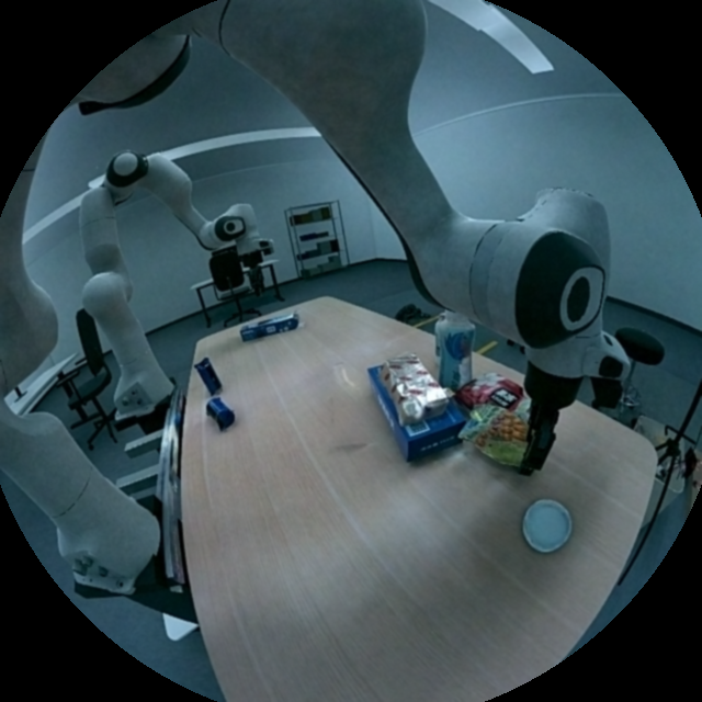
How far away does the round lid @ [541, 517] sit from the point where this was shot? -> Roughly 21.3 centimetres.
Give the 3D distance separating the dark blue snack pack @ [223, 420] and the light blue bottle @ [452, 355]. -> Roughly 46.3 centimetres.
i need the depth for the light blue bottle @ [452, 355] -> Roughly 42.6 centimetres.
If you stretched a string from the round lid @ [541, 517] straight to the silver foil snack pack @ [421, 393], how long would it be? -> Roughly 25.0 centimetres.
